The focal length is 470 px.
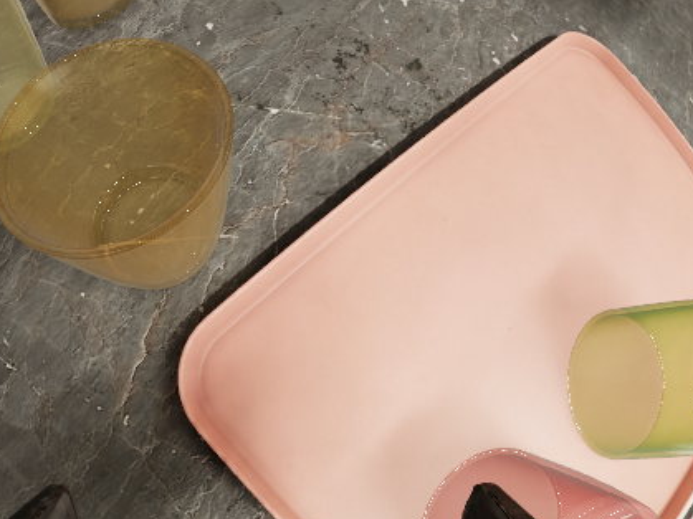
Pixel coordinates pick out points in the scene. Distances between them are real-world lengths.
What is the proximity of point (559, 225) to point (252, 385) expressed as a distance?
19.3 centimetres

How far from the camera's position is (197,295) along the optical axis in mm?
210

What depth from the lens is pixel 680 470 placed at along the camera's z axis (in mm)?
230

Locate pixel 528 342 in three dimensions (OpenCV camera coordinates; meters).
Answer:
(0.096, 0.040, 0.230)

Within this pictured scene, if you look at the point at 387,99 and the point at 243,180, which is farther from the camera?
the point at 387,99

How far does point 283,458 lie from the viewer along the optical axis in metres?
0.19

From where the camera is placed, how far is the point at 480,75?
0.28 metres

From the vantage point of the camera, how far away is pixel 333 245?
0.738ft

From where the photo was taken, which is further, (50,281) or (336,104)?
(336,104)

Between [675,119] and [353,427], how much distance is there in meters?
0.36

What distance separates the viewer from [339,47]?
0.885 ft

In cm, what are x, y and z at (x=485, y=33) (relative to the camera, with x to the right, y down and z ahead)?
(10.3, -16.0, 29.9)

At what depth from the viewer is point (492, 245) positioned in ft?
0.79

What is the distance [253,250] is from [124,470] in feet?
0.40

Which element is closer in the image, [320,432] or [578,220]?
[320,432]

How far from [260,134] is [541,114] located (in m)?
0.18

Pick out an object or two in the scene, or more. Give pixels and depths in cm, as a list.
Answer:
- green glass [639,367]: 18.1 cm
- short amber glass [90,200]: 19.5 cm

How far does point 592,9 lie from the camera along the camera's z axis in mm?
345
